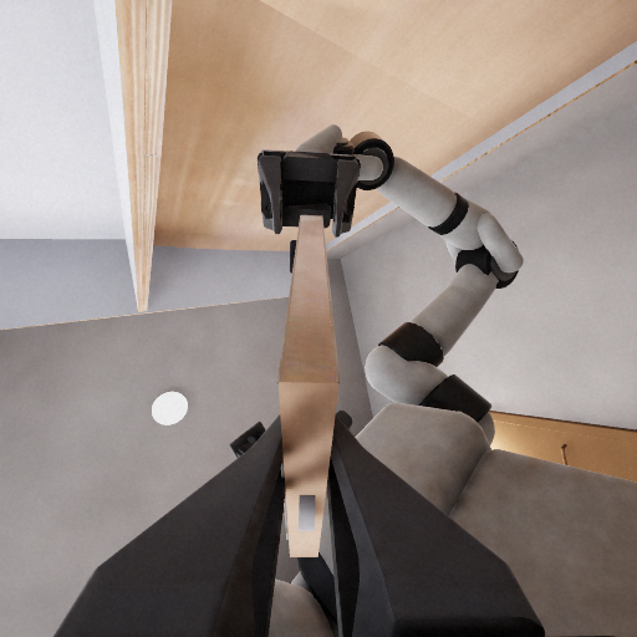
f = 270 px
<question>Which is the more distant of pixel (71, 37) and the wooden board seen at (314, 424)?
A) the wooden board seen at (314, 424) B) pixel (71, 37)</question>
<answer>B)</answer>
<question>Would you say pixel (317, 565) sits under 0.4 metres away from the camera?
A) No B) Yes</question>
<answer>B)</answer>
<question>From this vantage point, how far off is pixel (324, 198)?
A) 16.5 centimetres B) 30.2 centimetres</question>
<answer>B)</answer>
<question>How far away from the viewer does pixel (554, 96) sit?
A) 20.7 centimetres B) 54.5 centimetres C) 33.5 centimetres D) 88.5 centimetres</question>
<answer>D)</answer>
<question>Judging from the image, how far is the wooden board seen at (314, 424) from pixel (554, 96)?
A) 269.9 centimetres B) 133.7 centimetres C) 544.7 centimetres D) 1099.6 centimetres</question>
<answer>B)</answer>
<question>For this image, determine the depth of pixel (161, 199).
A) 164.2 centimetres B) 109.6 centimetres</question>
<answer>B)</answer>
